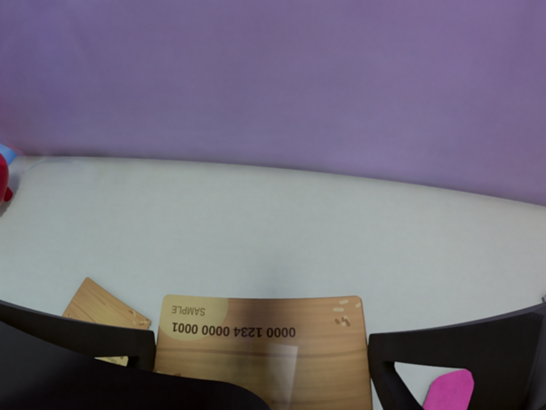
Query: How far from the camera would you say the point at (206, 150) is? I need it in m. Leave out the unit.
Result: 0.287
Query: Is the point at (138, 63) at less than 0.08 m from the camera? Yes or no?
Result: No.
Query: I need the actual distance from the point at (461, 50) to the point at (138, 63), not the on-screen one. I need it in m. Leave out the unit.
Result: 0.241
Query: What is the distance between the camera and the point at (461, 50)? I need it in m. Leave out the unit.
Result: 0.129
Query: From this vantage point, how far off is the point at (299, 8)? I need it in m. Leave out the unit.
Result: 0.132
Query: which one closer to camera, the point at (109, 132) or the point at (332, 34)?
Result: point at (332, 34)
